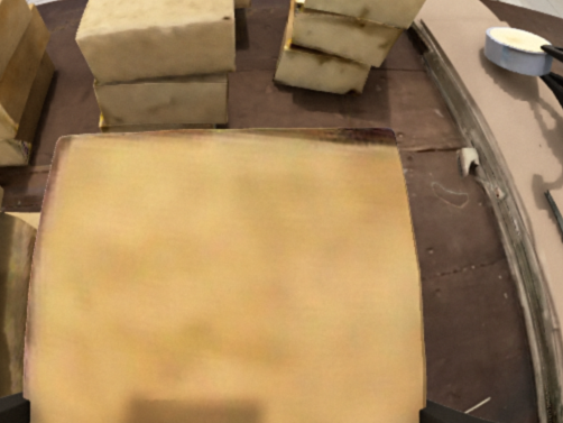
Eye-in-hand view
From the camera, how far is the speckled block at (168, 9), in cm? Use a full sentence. Looking through the camera, the speckled block at (168, 9) is about 17.5 cm away.
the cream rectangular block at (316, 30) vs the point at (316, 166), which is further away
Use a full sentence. Between the cream rectangular block at (316, 30) and the point at (316, 166), the one lying at greater depth is the cream rectangular block at (316, 30).
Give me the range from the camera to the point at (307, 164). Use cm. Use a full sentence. The point at (307, 164) appears at a camera distance of 7.7 cm.
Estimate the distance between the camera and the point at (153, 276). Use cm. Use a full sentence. From the viewpoint of this photo, the point at (153, 276) is 6.5 cm away.
